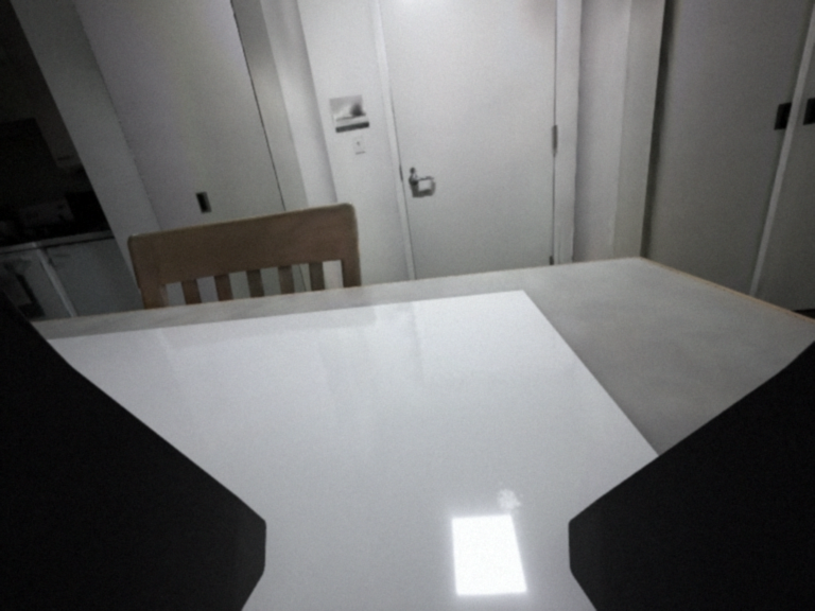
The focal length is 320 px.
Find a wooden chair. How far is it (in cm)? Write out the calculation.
Position in the image: (306, 229)
Endpoints: (133, 268), (359, 243)
Span in pixels = sqrt((359 - 133)^2 + (268 - 243)^2) = 227 px
True span: about 42.5 cm
Distance from the camera = focal length * true span / span in pixels = 320 * 42.5 / 227 = 59.9 cm
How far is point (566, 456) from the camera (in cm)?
15.3
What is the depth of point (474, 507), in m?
0.136
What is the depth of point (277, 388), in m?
0.248
